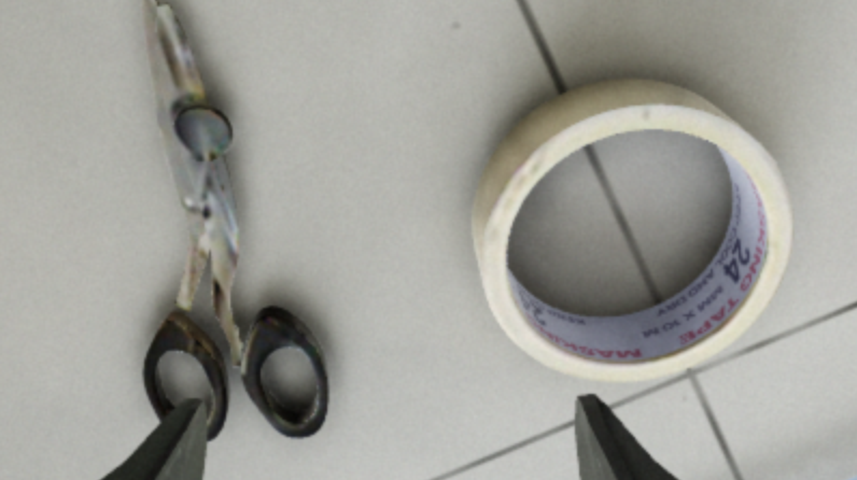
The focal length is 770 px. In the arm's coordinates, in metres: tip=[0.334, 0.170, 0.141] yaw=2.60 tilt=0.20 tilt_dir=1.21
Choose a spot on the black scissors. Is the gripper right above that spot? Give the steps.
Black scissors: at (169, 63)
Spot straight below the gripper: (392, 275)
Gap right in the image ≈ -0.063 m
Gap up in the image ≈ 0.073 m
Image right, in the arm's axes = (cos(yaw), sin(yaw)) = (cos(2.60), sin(2.60)) = (-0.857, 0.516)
Image up, in the arm's axes = (-sin(yaw), cos(yaw)) = (-0.516, -0.857)
Move = gap right × image right + gap up × image up = -0.063 × (-0.857, 0.516) + 0.073 × (-0.516, -0.857) = (0.016, -0.095) m
Goal = tip + move = (0.334, 0.170) + (0.016, -0.095) = (0.350, 0.075) m
Distance to move = √(0.016² + (-0.095)²) = 0.096 m
Lined up (within 0.02 m)? 0.096 ≥ 0.02, so no
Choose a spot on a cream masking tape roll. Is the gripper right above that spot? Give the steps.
Cream masking tape roll: at (754, 209)
Spot straight below the gripper: (392, 275)
Gap right in the image ≈ 0.109 m
Gap up in the image ≈ 0.030 m
Image right, in the arm's axes = (cos(yaw), sin(yaw)) = (cos(2.60), sin(2.60)) = (-0.857, 0.516)
Image up, in the arm's axes = (-sin(yaw), cos(yaw)) = (-0.516, -0.857)
Move = gap right × image right + gap up × image up = 0.109 × (-0.857, 0.516) + 0.030 × (-0.516, -0.857) = (-0.109, 0.031) m
Goal = tip + move = (0.334, 0.170) + (-0.109, 0.031) = (0.225, 0.201) m
Distance to move = √((-0.109)² + 0.031²) = 0.113 m
Lined up (within 0.02 m)? 0.113 ≥ 0.02, so no
